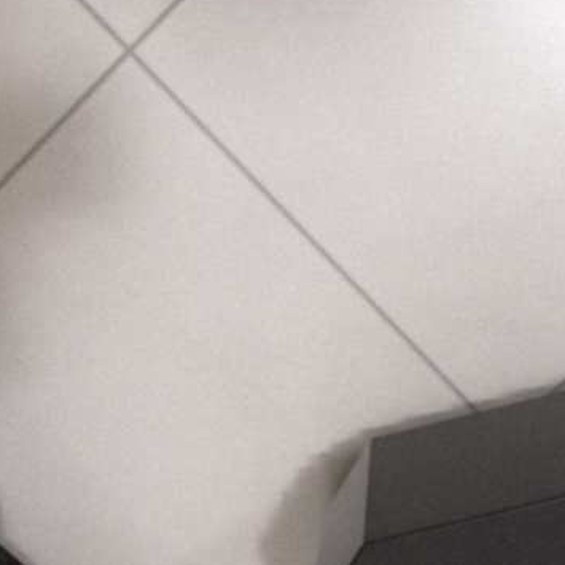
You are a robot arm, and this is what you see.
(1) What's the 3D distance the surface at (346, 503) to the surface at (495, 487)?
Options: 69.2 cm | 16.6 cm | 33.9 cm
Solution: 16.6 cm
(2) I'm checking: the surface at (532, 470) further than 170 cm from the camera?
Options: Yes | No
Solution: No
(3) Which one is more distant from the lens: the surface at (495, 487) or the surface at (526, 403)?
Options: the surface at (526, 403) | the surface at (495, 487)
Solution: the surface at (526, 403)
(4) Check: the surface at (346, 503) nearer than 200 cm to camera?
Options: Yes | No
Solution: Yes
